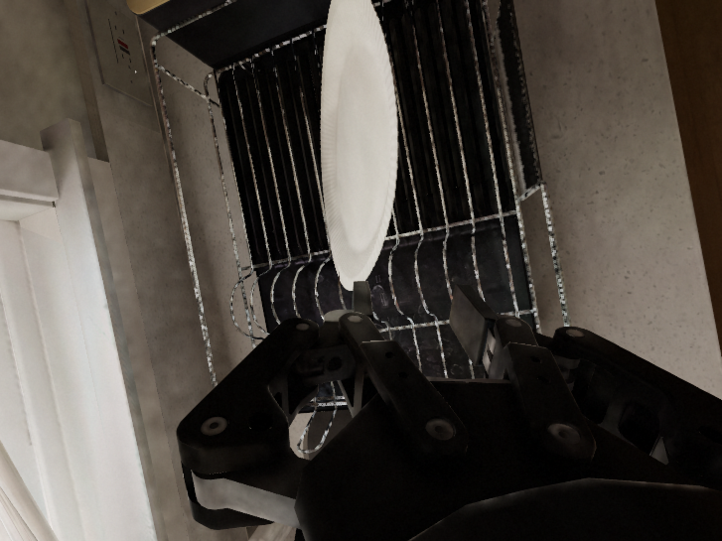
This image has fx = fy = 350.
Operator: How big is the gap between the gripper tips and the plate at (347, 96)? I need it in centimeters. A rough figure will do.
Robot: Roughly 21 centimeters.
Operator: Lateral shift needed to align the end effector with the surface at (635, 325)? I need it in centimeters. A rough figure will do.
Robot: I'd say 29 centimeters right.
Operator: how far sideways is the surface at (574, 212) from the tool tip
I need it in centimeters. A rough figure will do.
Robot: From here, 23 centimeters right.
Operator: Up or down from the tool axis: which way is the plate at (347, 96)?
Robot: Move up.
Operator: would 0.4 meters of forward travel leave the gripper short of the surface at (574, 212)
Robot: No.
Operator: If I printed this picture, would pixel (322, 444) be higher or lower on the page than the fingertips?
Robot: Pixel (322, 444) is lower in the picture.
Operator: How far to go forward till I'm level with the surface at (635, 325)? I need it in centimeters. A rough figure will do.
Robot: 18 centimeters ahead.
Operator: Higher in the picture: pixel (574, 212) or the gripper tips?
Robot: Pixel (574, 212) is higher in the picture.
